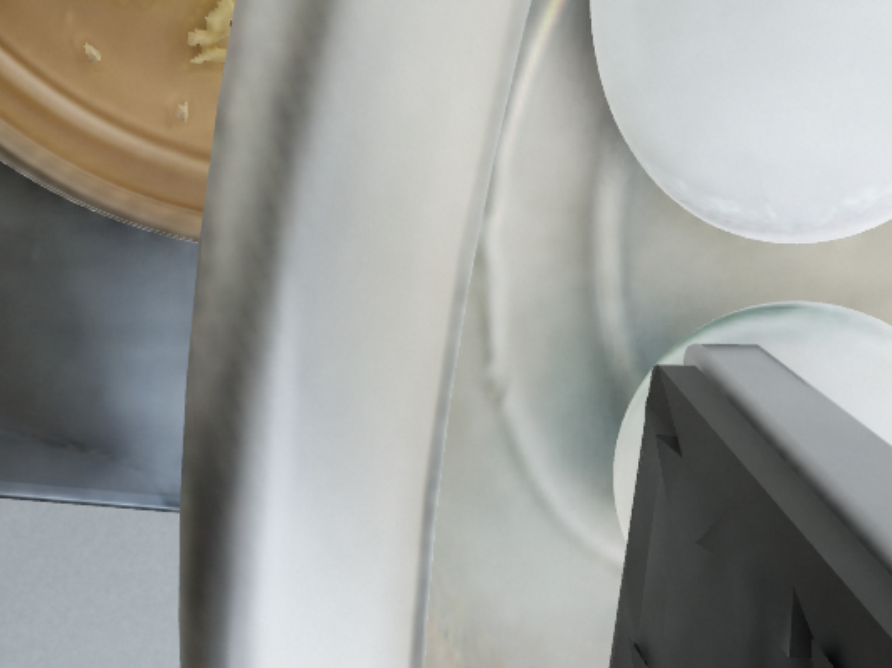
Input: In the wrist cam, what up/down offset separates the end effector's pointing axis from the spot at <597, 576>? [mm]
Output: Down 56mm.
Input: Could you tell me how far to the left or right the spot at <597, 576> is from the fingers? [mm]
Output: Right 51mm.
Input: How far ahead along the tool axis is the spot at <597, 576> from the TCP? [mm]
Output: 112mm.
